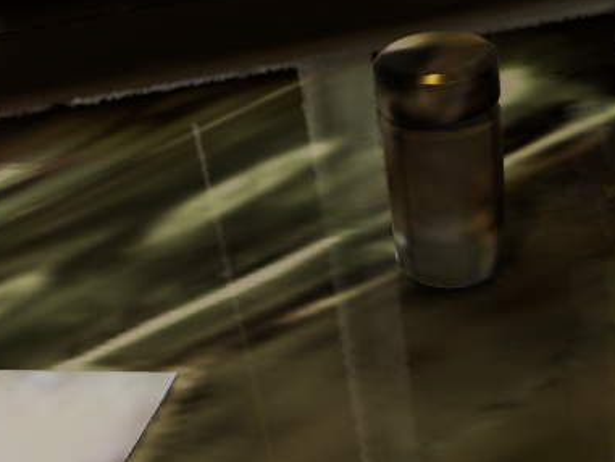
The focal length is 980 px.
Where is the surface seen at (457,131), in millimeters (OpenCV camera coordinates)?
(53, -35, 358)

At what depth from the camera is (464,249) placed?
38.5cm

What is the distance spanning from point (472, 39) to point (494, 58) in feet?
0.051

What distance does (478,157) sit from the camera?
14.38 inches

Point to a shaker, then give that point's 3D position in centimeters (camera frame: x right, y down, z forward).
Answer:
(431, 134), at (4.4, -3.5, 35.9)

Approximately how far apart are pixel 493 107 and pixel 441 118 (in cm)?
2.4

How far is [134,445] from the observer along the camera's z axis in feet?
1.123

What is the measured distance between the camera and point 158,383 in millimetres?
369

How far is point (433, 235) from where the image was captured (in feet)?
1.256

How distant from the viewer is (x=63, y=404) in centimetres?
36.6

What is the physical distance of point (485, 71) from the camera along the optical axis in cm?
35.0

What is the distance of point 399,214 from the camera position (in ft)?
1.277

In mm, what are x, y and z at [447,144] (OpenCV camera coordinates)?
(50, -31, 359)

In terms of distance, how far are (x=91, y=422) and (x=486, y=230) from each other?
166 millimetres
